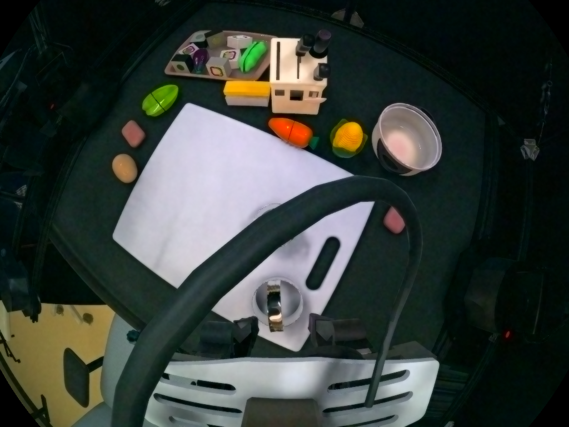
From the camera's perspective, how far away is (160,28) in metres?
0.375

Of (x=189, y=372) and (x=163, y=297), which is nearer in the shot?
(x=189, y=372)

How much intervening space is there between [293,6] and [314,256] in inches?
22.01

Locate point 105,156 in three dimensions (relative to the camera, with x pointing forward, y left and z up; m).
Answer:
(0.337, 0.360, 0.114)

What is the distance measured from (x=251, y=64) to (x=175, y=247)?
338 millimetres

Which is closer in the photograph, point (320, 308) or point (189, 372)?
point (189, 372)

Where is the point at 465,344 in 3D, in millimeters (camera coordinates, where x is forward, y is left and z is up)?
(258, -325, -236)

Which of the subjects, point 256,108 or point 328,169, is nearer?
point 328,169

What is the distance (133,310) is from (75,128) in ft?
1.365

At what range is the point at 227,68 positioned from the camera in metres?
0.336

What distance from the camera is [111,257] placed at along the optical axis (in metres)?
0.309

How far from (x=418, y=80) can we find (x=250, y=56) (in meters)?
0.351

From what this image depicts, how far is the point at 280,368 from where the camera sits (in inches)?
2.82

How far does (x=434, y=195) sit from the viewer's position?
1.068 ft

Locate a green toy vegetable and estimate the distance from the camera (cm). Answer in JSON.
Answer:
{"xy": [151, 108], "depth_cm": 32.1}

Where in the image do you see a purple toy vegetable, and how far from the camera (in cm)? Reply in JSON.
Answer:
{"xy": [202, 56], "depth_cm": 33.3}

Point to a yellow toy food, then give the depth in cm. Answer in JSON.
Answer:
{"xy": [345, 136], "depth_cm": 27.0}

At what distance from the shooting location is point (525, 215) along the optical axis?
12.39 inches

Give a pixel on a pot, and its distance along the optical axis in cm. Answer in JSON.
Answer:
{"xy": [395, 144], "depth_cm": 33.5}

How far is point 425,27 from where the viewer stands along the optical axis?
0.285 metres

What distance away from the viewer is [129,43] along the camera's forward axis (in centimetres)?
39.2

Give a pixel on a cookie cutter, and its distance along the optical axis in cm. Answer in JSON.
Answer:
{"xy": [273, 302], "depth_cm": 22.1}
